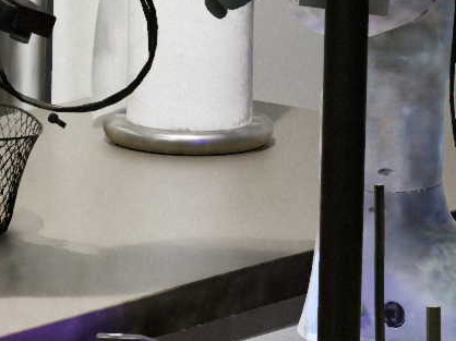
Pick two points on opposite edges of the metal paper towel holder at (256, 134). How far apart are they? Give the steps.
Actual span ≈ 18.0 cm
Edges: (103, 130), (272, 134)
Span in the image = sqrt((272 - 103)^2 + (134 - 130)^2) = 169 px
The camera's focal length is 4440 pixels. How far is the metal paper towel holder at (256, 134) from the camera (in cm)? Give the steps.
Depth = focal length * actual span / span in the image = 4440 * 18.0 / 169 = 472.9 cm
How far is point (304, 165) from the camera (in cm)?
465.3
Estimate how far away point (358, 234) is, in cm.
354.0
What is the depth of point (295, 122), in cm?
487.6
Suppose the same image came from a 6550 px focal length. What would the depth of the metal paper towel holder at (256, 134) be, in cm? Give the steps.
Depth = focal length * actual span / span in the image = 6550 * 18.0 / 169 = 697.6 cm
